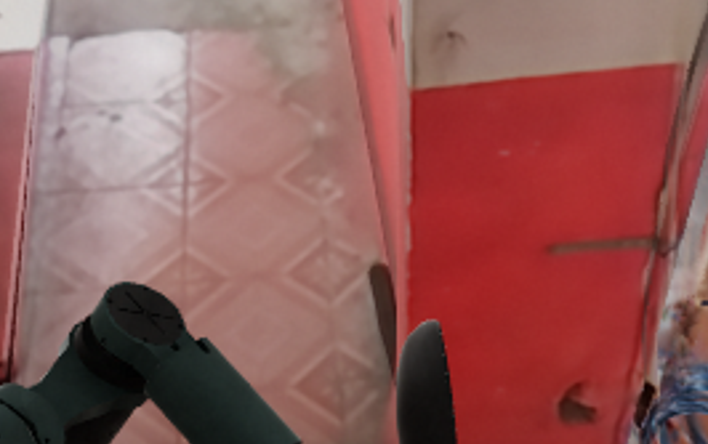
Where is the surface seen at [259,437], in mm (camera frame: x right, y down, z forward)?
(-51, 117, 633)

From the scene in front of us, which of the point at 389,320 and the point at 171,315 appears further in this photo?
the point at 389,320

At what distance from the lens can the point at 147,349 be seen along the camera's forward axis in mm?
656

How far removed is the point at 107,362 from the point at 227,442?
3.46 inches

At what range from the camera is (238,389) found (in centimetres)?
64.8

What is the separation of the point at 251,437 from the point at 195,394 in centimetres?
3.9

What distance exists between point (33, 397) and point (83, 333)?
7.3cm

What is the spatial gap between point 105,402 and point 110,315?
0.049m

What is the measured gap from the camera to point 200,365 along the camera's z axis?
64.9cm

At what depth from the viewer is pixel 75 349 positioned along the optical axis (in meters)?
0.676

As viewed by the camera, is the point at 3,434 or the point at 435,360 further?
the point at 435,360

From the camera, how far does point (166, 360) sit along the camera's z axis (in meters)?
0.649

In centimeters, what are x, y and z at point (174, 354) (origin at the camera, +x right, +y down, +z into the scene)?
(-9.9, 7.4, 64.9)

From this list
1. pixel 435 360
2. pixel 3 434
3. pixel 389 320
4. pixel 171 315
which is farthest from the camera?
pixel 389 320

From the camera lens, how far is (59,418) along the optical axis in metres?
0.631

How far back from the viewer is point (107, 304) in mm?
664

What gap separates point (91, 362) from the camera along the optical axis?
66.7 centimetres
